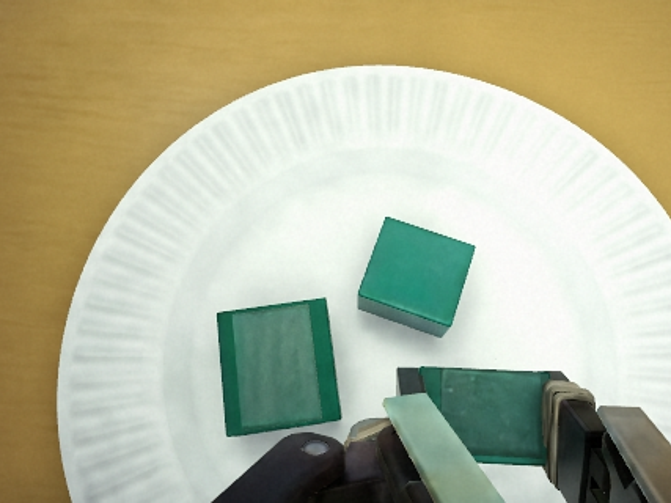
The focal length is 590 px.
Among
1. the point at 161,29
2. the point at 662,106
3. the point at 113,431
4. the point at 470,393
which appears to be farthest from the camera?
the point at 161,29

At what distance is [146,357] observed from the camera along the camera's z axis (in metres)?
0.214

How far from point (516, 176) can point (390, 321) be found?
7.5 centimetres

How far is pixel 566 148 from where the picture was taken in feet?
0.747

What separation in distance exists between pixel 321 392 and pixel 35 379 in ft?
0.368

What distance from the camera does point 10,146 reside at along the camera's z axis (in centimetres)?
25.6

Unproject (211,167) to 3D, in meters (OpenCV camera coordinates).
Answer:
(-0.048, -0.033, 0.232)

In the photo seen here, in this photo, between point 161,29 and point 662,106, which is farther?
point 161,29

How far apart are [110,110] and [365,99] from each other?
0.111 meters

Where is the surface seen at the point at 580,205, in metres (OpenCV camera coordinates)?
(0.094, -0.018, 0.223)

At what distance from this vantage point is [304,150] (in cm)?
23.8

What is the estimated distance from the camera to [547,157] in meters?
0.228

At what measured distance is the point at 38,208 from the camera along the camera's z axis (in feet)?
0.812

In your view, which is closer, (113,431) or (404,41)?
(113,431)

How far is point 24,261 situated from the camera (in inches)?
9.47

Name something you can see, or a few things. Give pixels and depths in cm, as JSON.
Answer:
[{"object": "green block", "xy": [420, 286], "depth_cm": 20.4}]

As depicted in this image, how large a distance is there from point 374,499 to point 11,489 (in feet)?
0.527

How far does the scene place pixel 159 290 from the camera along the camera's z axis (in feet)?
0.727
